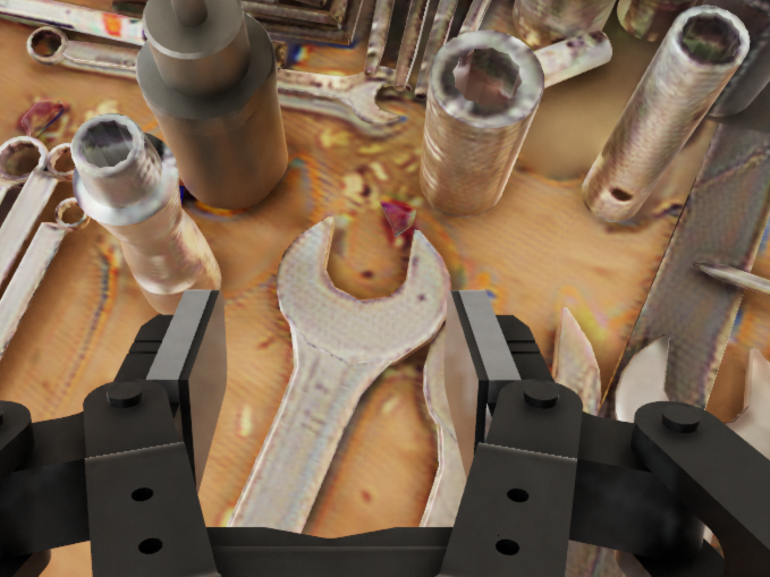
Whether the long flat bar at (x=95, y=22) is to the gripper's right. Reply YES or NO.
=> NO
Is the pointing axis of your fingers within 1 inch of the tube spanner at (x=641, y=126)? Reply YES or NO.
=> NO
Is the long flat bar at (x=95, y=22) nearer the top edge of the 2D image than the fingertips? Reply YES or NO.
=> YES
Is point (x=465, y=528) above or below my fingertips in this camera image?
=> below
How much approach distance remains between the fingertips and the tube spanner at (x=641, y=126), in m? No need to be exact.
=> 0.08 meters
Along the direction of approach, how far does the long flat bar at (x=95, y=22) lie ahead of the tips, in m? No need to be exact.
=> 0.16 meters
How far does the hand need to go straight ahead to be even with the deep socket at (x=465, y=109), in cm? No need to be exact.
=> 8 centimeters
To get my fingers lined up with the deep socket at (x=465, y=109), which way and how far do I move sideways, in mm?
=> right: 34 millimeters
